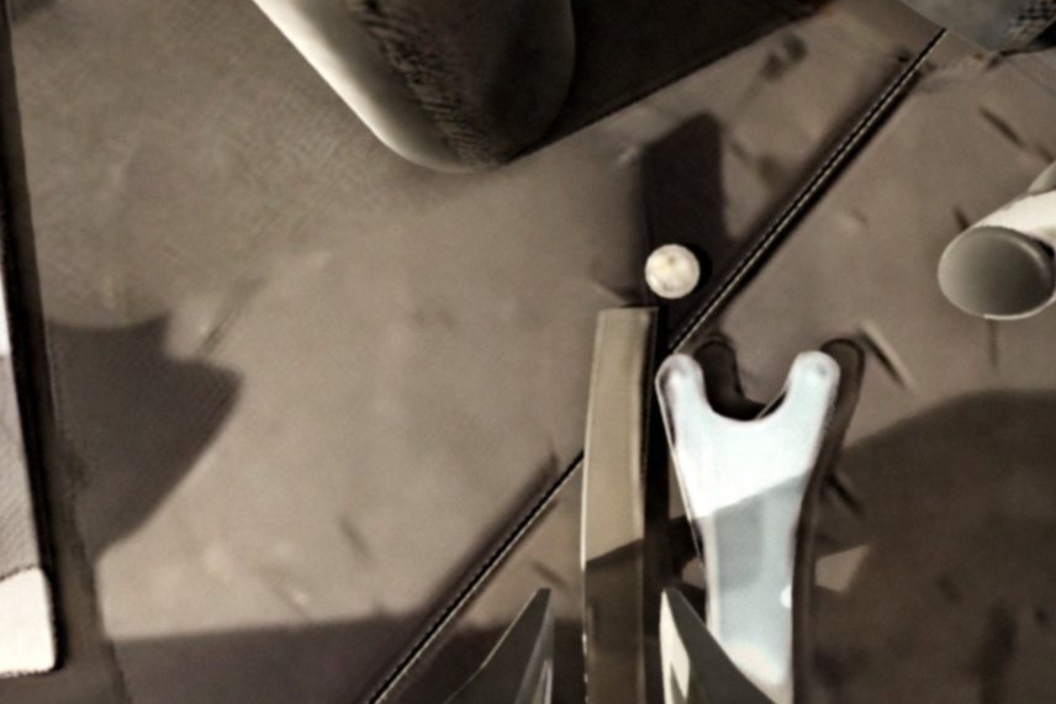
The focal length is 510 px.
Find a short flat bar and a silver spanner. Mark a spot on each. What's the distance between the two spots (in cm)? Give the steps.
Short flat bar: at (610, 586), depth ≈ 12.1 cm
Silver spanner: at (748, 617), depth ≈ 12.2 cm
Offset in the image plane ≈ 3.4 cm
Depth offset = 12.2 − 12.1 = 0.1 cm
Distance = √(offset in the image plane² + depth offset²) = √(3.4² + 0.1²) = 3.4 cm
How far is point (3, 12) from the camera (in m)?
0.133
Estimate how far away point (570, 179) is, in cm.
13.0
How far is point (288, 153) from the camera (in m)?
0.131
